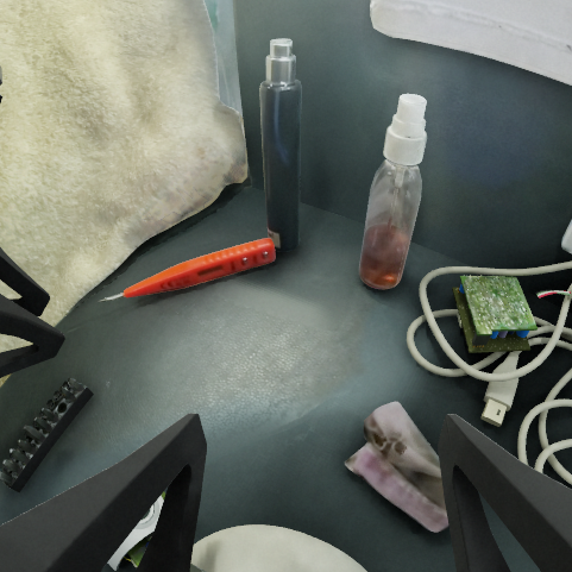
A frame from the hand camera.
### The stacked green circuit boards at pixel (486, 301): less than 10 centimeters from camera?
nope

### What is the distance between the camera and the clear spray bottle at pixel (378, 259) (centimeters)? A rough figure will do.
24 centimeters

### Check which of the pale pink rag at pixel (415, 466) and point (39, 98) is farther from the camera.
point (39, 98)

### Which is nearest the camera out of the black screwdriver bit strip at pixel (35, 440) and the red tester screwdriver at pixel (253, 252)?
the black screwdriver bit strip

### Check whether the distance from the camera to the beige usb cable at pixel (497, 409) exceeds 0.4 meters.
nope

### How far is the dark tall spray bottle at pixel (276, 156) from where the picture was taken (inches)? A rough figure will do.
9 inches

